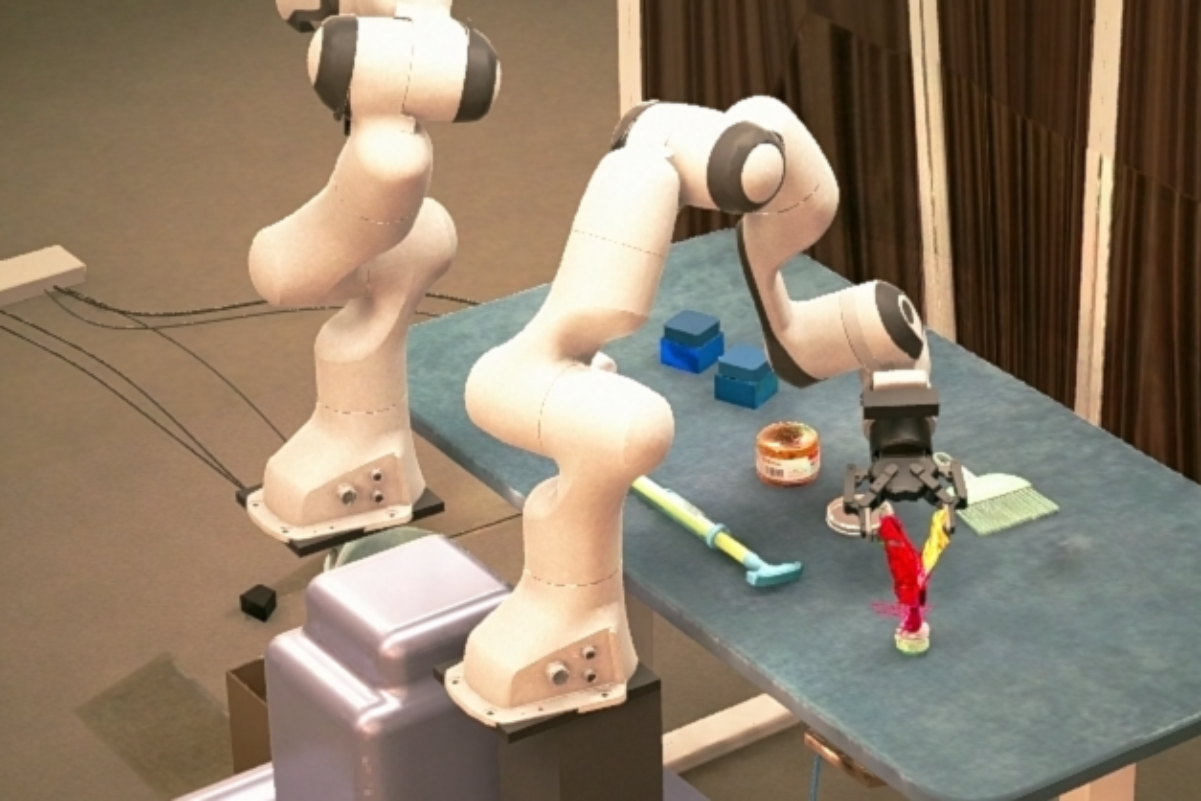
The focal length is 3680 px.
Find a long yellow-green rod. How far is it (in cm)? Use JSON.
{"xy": [761, 573], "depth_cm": 439.8}
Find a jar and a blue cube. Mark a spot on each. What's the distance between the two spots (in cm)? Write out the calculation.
Jar: pixel (784, 466), depth ≈ 460.9 cm
Blue cube: pixel (686, 330), depth ≈ 489.1 cm
Gap across the image ≈ 21.5 cm
Depth gap = 489.1 - 460.9 = 28.2 cm
Straight-line distance = √(gap across the image² + depth gap²) = √(21.5² + 28.2²) = 35.5 cm
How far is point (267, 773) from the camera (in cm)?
466.6
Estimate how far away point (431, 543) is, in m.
4.451
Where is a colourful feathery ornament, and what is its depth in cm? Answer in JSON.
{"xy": [910, 589], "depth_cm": 424.4}
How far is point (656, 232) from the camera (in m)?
4.048
